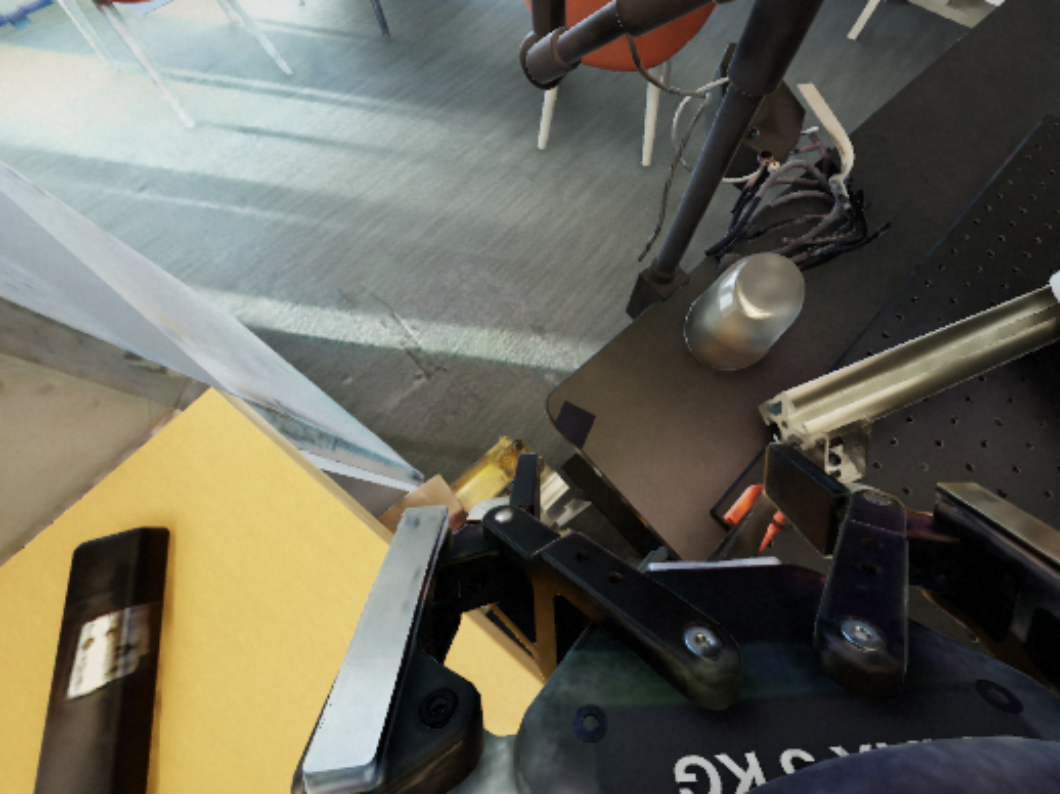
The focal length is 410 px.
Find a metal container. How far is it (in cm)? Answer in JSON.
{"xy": [752, 314], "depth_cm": 28.5}
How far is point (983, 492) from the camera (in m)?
0.103
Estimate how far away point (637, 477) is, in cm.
29.8
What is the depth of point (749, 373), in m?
0.333
